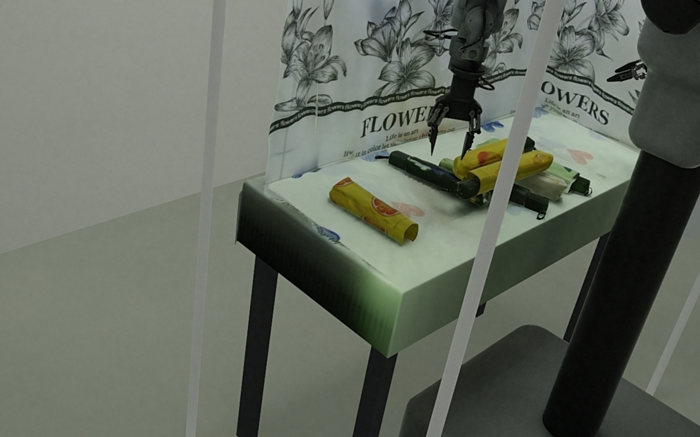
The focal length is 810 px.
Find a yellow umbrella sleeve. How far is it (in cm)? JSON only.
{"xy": [355, 204], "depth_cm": 162.6}
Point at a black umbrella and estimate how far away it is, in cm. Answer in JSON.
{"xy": [470, 189], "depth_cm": 167.8}
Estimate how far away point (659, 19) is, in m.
1.235
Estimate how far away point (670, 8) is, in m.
1.217
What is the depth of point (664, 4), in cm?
122.0
